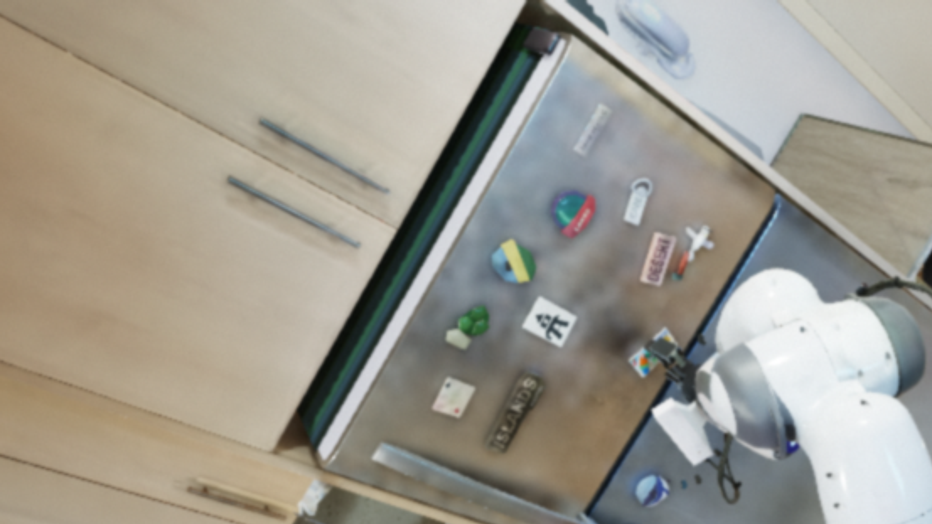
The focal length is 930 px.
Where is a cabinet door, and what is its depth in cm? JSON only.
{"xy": [196, 273], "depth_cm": 130.6}
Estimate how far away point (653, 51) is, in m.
2.275
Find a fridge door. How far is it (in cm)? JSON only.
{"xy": [560, 435], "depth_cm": 160.6}
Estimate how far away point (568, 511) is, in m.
1.683
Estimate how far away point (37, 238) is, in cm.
119.8
